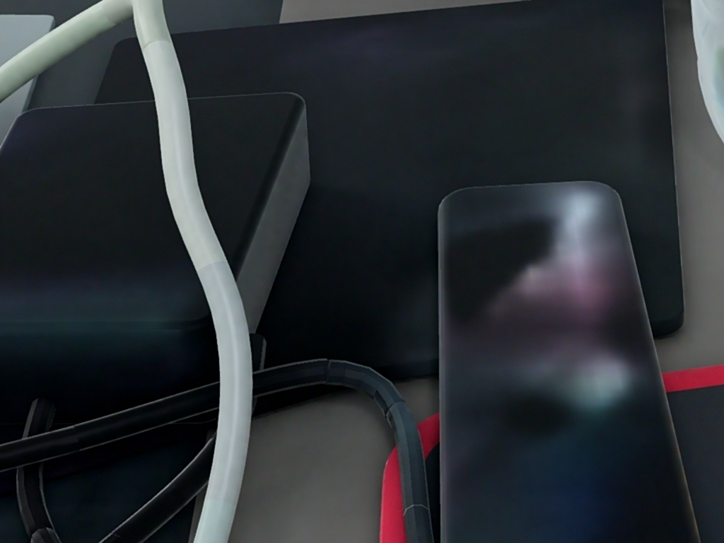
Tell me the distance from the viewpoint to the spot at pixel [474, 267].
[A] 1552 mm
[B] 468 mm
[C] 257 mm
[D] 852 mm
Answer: B
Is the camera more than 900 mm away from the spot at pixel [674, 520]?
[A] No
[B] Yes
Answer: A
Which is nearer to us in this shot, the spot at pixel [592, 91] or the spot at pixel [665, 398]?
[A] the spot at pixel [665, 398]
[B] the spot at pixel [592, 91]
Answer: A
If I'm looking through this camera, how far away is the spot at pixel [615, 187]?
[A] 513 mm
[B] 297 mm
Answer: A
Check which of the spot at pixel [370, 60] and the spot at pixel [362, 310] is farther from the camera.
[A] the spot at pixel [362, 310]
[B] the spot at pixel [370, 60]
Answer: B
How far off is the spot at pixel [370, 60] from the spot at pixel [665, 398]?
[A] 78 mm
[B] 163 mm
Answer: B
